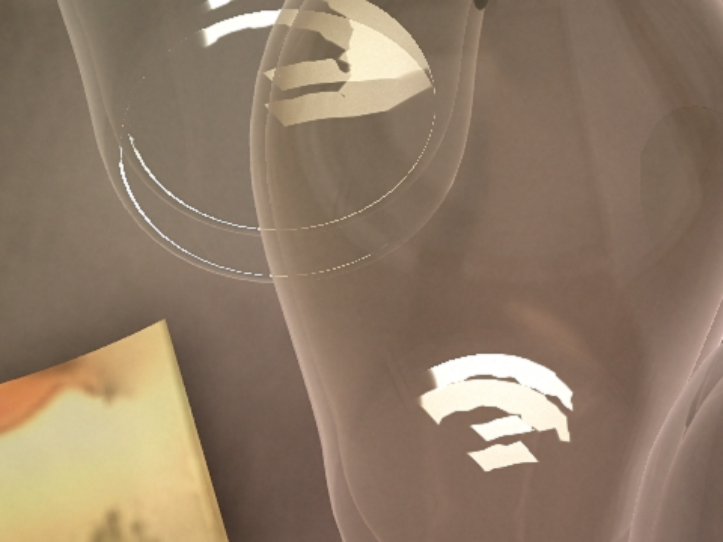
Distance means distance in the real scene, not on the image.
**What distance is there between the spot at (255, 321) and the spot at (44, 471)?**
Approx. 2.5 inches

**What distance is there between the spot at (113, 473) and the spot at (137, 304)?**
Approx. 2.1 inches

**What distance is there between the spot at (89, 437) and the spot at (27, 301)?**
Approx. 2.0 inches

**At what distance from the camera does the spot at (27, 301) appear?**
Approx. 25.2 inches

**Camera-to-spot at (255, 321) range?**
Approx. 25.1 inches

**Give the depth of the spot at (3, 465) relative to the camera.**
Approx. 23.6 inches

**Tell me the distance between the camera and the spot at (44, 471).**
Approx. 23.5 inches

